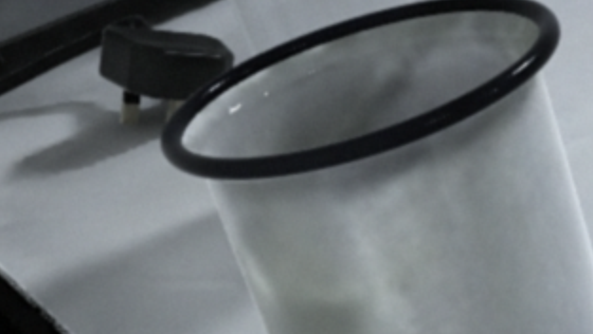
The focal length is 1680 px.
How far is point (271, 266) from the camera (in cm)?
36.4
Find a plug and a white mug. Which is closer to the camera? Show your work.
Plug: at (152, 65), depth ~ 64.7 cm
White mug: at (408, 126), depth ~ 33.6 cm
Compare the depths: 33.6 < 64.7
Closer: white mug
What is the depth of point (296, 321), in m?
0.369
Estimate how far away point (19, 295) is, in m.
0.545
